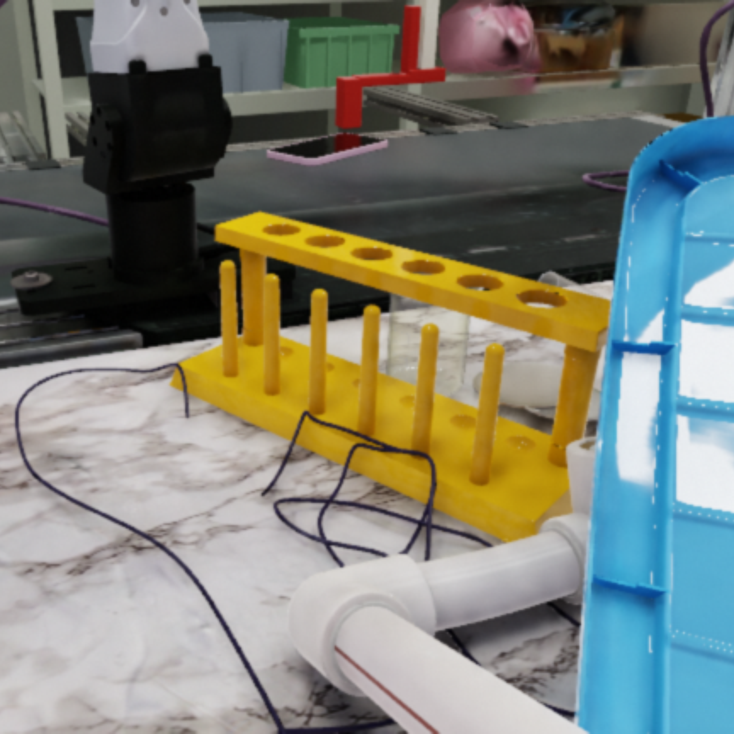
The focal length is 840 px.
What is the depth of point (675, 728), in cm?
22.9
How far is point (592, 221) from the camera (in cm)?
79.9
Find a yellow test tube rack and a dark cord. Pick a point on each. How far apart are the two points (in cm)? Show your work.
Yellow test tube rack: pixel (525, 476), depth ≈ 38.8 cm
Dark cord: pixel (328, 729), depth ≈ 27.8 cm
Gap in the image plane ≈ 12.1 cm
Depth gap = 38.8 − 27.8 = 11.0 cm
Total distance = √(gap in the image plane² + depth gap²) = √(12.1² + 11.0²) = 16.4 cm
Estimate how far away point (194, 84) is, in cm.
52.2
